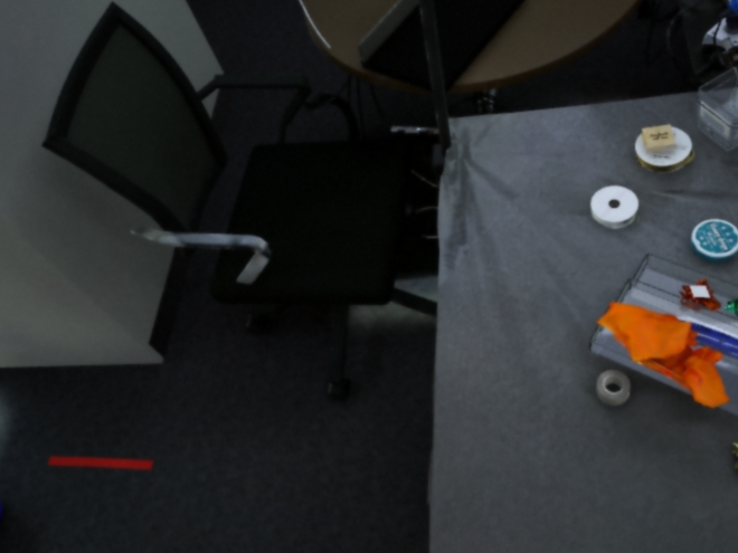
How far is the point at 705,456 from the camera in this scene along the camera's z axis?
1057 millimetres

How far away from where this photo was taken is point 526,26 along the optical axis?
1669 millimetres

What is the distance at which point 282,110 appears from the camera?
2759mm

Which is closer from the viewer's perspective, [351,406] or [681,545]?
[681,545]

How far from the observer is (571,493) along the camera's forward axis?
3.527 feet

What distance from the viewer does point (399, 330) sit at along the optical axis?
2124 millimetres

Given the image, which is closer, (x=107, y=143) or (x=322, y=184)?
(x=107, y=143)

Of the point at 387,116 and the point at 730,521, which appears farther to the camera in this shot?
the point at 387,116

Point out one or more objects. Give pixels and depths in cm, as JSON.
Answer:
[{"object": "orange cloth", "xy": [703, 381], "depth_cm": 99.9}, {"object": "chair", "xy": [350, 230], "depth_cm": 177.7}]

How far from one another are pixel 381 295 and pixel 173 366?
0.887 meters

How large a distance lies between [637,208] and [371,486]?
3.338ft

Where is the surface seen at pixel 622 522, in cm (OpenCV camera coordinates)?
(36.5, 35.5, 103.7)

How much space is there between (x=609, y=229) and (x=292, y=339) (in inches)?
45.39

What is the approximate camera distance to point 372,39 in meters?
1.683

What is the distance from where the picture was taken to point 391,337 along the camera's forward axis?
6.942ft

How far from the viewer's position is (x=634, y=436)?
3.598ft

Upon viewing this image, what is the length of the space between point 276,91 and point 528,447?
206.4 centimetres

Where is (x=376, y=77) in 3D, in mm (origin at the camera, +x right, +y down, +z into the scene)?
(17, -472, 1699)
